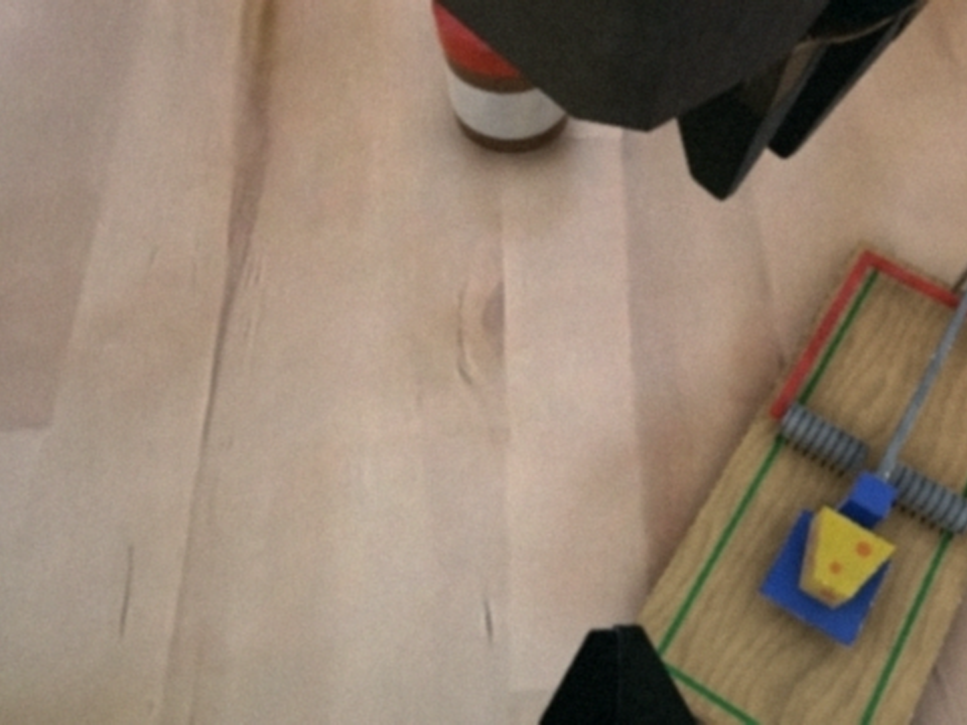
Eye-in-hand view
Is the cheese left or right of the robot hand?
Answer: Right
would 5.3 cm of forward travel leave the gripper short of the cheese
Return a boolean.
Answer: True
Give the horizontal offset in the image from the fingertips to point (222,244). Roughly is fine.
Answer: Left: 13 cm
Looking at the image, is point (158,643) situated on the gripper's left or right?
Answer: Left
How far does the hand have to reach forward to get level with point (158,643)? Roughly is fine.
Answer: Approx. 10 cm
